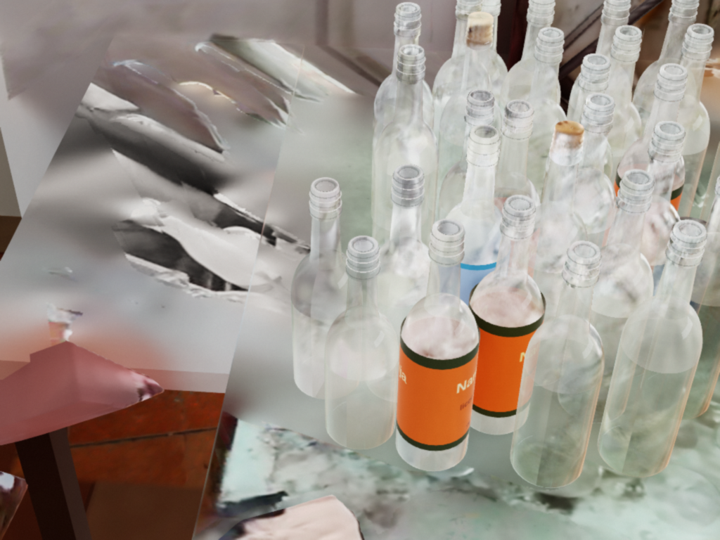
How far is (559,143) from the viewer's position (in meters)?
0.983

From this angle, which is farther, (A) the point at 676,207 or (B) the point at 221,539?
(A) the point at 676,207

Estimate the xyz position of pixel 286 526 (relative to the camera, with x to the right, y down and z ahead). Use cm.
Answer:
(-6.8, 23.7, 101.3)

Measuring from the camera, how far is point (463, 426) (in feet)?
3.387

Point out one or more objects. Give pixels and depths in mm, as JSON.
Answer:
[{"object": "glass bottle", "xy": [432, 436], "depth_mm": 1026}]

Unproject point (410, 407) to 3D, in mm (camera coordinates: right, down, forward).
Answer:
(46, 127, 1015)

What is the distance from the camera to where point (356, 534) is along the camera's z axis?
994 millimetres

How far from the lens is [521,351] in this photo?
40.30 inches

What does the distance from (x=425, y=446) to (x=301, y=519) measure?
0.438ft

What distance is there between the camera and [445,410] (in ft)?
3.292

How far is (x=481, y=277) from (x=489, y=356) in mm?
79

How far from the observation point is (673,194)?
1.151 m

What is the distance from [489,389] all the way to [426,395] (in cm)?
9.1

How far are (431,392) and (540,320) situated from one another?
12.3cm

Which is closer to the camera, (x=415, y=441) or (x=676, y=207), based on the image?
(x=415, y=441)

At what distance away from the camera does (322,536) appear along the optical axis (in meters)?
0.993

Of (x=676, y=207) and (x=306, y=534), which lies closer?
(x=306, y=534)

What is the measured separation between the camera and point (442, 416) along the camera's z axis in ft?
3.309
